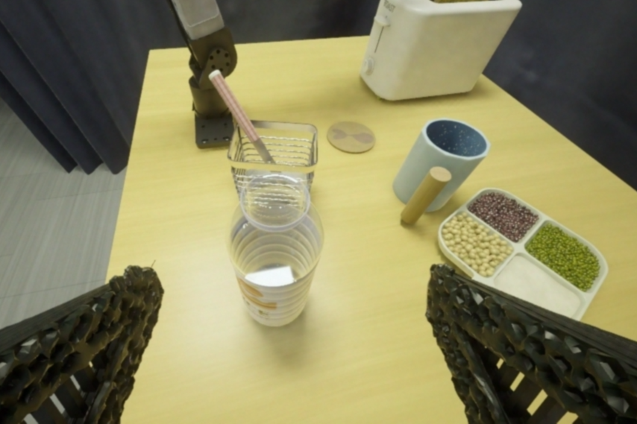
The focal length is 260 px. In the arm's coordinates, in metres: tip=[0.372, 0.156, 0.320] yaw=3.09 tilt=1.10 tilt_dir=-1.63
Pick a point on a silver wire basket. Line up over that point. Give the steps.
Silver wire basket: pixel (259, 124)
Where the gripper would land: (280, 359)
Gap right in the image: about -0.033 m
Gap up in the image: about 0.263 m
Image right, in the arm's axes = (cos(yaw), sin(yaw)) = (cos(3.09), sin(3.09)) = (-0.999, 0.052)
Image up, in the arm's axes = (-sin(yaw), cos(yaw)) = (-0.052, -0.999)
Move = gap right * image right + gap up * image up = -0.033 * (-0.999, 0.052) + 0.263 * (-0.052, -0.999) = (0.019, -0.264) m
New position = tip + move = (0.372, 0.156) + (0.019, -0.264) = (0.391, -0.108) m
Distance to move = sqrt(0.019^2 + (-0.264)^2) = 0.265 m
Lined up already (within 0.02 m)? 0.265 >= 0.02, so no
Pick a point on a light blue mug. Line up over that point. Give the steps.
Light blue mug: pixel (424, 165)
Where the gripper would land: (280, 359)
Gap right in the image: about 0.183 m
Gap up in the image: about 0.213 m
Image right, in the arm's axes = (cos(yaw), sin(yaw)) = (cos(3.09), sin(3.09)) = (-0.999, 0.052)
Image up, in the arm's axes = (-sin(yaw), cos(yaw)) = (-0.052, -0.999)
Move = gap right * image right + gap up * image up = 0.183 * (-0.999, 0.052) + 0.213 * (-0.052, -0.999) = (-0.194, -0.203) m
New position = tip + move = (0.372, 0.156) + (-0.194, -0.203) = (0.178, -0.047) m
Distance to move = sqrt((-0.194)^2 + (-0.203)^2) = 0.281 m
Lined up already (within 0.02 m)? 0.281 >= 0.02, so no
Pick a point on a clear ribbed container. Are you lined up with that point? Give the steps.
Clear ribbed container: pixel (282, 241)
Where the gripper would land: (280, 359)
Gap right in the image: about -0.002 m
Gap up in the image: about 0.046 m
Image right, in the arm's axes = (cos(yaw), sin(yaw)) = (cos(3.09), sin(3.09)) = (-0.999, 0.052)
Image up, in the arm's axes = (-sin(yaw), cos(yaw)) = (-0.052, -0.999)
Move = gap right * image right + gap up * image up = -0.002 * (-0.999, 0.052) + 0.046 * (-0.052, -0.999) = (0.000, -0.046) m
New position = tip + move = (0.372, 0.156) + (0.000, -0.046) = (0.372, 0.110) m
Distance to move = sqrt(0.000^2 + (-0.046)^2) = 0.046 m
Lined up (within 0.02 m)? 0.046 >= 0.02, so no
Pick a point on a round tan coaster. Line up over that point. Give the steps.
Round tan coaster: pixel (352, 138)
Where the gripper would land: (280, 359)
Gap right in the image: about 0.130 m
Gap up in the image: about 0.355 m
Image right, in the arm's axes = (cos(yaw), sin(yaw)) = (cos(3.09), sin(3.09)) = (-0.999, 0.052)
Image up, in the arm's axes = (-sin(yaw), cos(yaw)) = (-0.052, -0.999)
Move = gap right * image right + gap up * image up = 0.130 * (-0.999, 0.052) + 0.355 * (-0.052, -0.999) = (-0.148, -0.348) m
New position = tip + move = (0.372, 0.156) + (-0.148, -0.348) = (0.224, -0.192) m
Distance to move = sqrt((-0.148)^2 + (-0.348)^2) = 0.378 m
Lined up already (within 0.02 m)? 0.378 >= 0.02, so no
